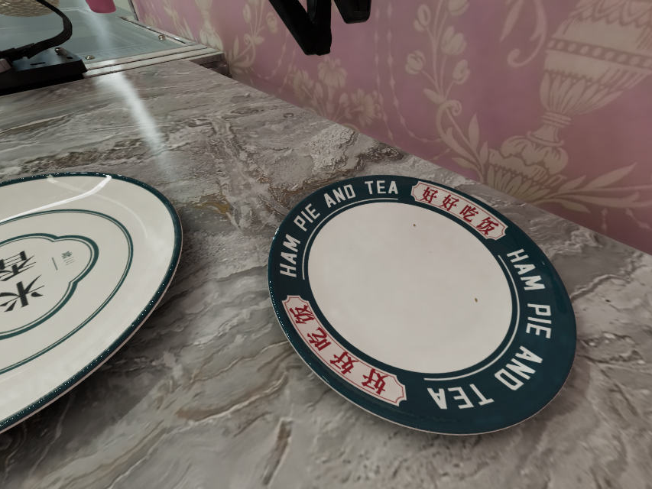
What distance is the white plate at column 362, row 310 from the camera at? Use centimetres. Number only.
16.0
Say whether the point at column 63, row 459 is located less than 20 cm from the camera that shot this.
yes
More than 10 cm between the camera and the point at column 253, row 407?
yes
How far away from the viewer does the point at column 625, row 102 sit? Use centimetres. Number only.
22.6
